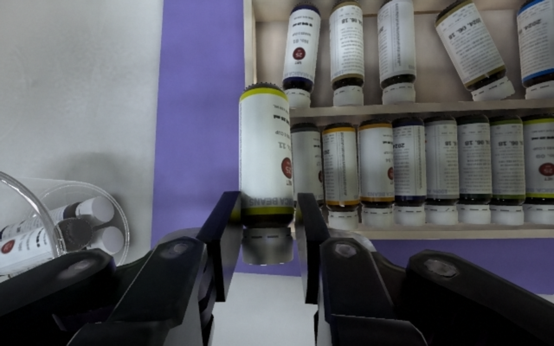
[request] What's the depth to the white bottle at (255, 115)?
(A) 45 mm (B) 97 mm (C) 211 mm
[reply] B
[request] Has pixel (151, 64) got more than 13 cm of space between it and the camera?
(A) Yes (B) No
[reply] A
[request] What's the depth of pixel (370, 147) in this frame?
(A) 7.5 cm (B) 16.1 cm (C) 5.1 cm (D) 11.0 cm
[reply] B
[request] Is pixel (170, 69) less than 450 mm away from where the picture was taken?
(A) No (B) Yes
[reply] B
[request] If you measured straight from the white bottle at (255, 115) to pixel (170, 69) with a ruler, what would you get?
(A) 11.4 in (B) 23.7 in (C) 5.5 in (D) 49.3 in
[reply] C
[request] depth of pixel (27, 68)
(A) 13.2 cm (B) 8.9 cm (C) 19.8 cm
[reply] C
